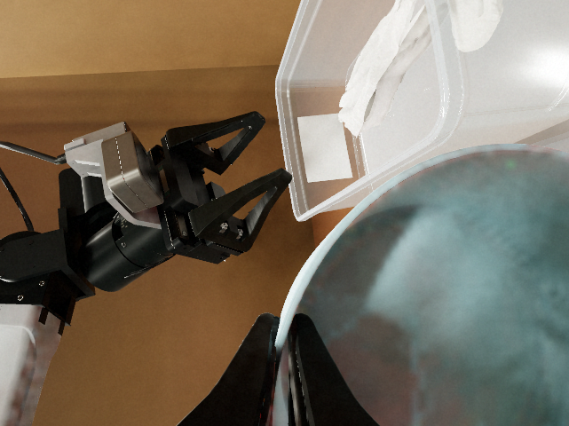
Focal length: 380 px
1. Lateral offset, tool tip to the white crumpled napkin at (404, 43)?
Options: left by 93 millimetres | right by 93 millimetres
right by 93 millimetres
2. distance camera the white crumpled napkin
Options: 313 millimetres | 155 millimetres
313 millimetres
3. How much up or down, in end-effector terms, separates the jaws' aim from the white crumpled napkin?
Options: up by 47 millimetres | down by 47 millimetres
up by 47 millimetres
